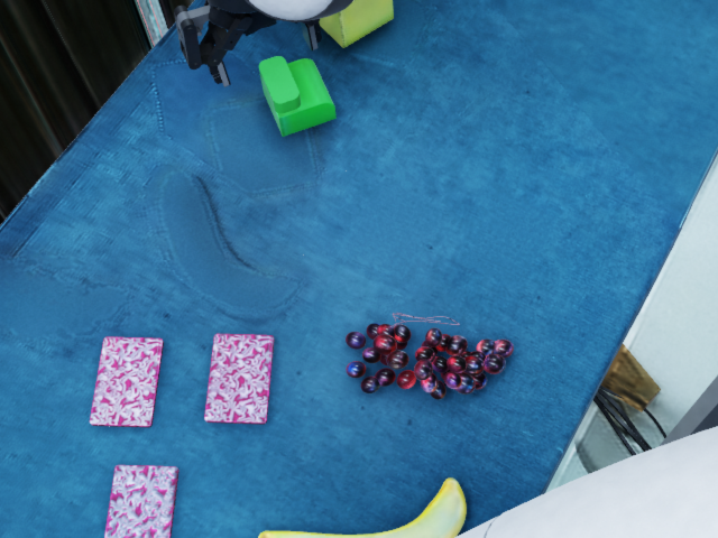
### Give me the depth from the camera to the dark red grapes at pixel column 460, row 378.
36.3 inches

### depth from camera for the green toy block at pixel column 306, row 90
41.9 inches

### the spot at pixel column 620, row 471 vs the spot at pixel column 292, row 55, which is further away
the spot at pixel column 292, row 55

